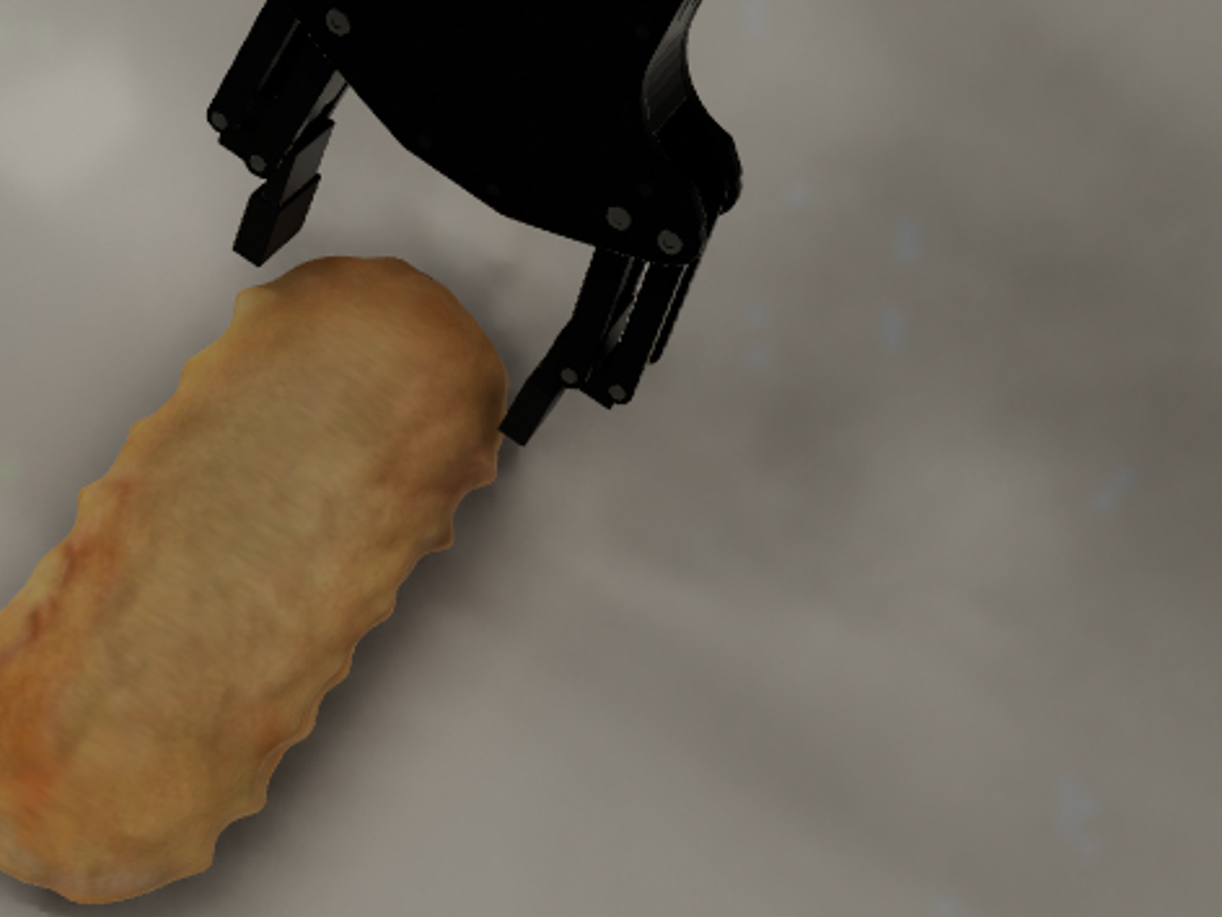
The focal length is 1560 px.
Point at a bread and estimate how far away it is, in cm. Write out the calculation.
Location: (335, 501)
Endpoints: (9, 875), (436, 280)
Size in pixels = sqrt((436 - 9)^2 + (875 - 280)^2) = 732 px
Physical size ≈ 15.0 cm
Distance from the camera = focal length * physical size / size in pixels = 1560 * 15.0 / 732 = 32.0 cm
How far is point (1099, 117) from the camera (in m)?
0.403
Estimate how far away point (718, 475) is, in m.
0.375
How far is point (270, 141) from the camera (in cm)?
30.3
